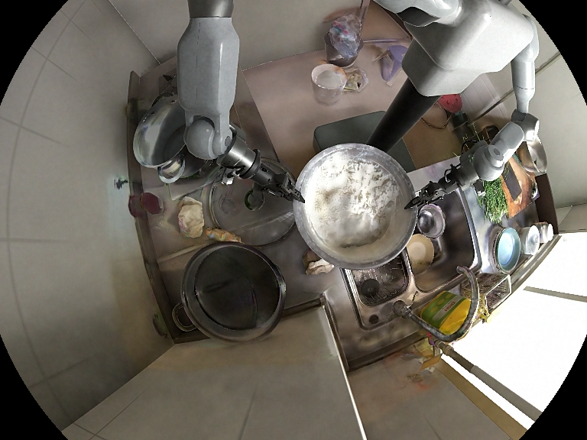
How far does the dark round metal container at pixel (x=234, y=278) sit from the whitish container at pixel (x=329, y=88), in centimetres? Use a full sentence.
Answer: The vector from the whitish container at pixel (x=329, y=88) to the dark round metal container at pixel (x=234, y=278) has a length of 138.6 cm.
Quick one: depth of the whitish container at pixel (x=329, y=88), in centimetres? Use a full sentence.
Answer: In this image, the depth of the whitish container at pixel (x=329, y=88) is roughly 133.0 cm.
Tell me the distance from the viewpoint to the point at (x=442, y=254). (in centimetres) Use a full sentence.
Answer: Looking through the camera, the point at (x=442, y=254) is about 88.8 cm away.
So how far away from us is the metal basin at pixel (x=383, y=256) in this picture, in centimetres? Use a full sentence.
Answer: The metal basin at pixel (x=383, y=256) sits 56.6 cm from the camera.
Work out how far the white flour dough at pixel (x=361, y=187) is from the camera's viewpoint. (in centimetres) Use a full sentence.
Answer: The distance between the lens and the white flour dough at pixel (x=361, y=187) is 66.5 cm.
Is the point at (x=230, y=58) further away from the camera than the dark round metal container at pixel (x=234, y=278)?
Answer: No
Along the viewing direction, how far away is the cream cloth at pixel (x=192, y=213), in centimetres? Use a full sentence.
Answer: The camera's distance to the cream cloth at pixel (x=192, y=213) comes out to 68.1 cm.
